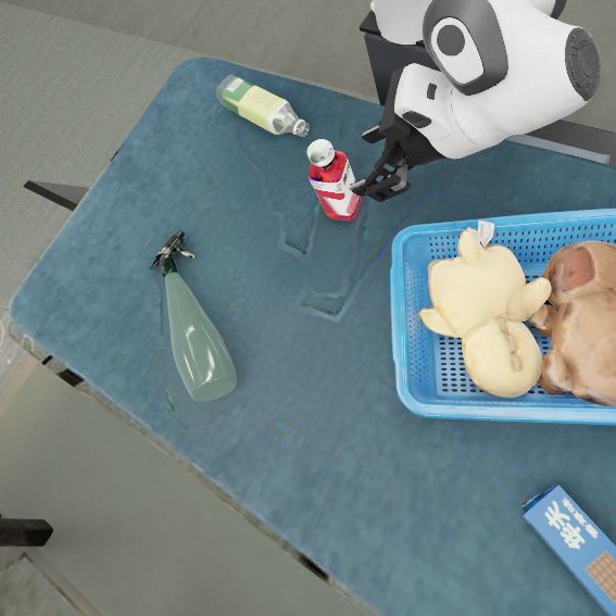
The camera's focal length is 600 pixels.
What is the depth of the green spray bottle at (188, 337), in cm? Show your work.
Real span ≈ 7.3 cm
Opposite edges: (171, 345), (214, 327)
Span in the image = √((214 − 171)² + (345 − 327)²) = 47 px
Depth = focal length × real span ÷ span in the image = 600 × 7.3 ÷ 47 = 93.2 cm
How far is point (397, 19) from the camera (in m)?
1.096
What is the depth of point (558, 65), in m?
0.571
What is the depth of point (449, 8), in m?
0.608
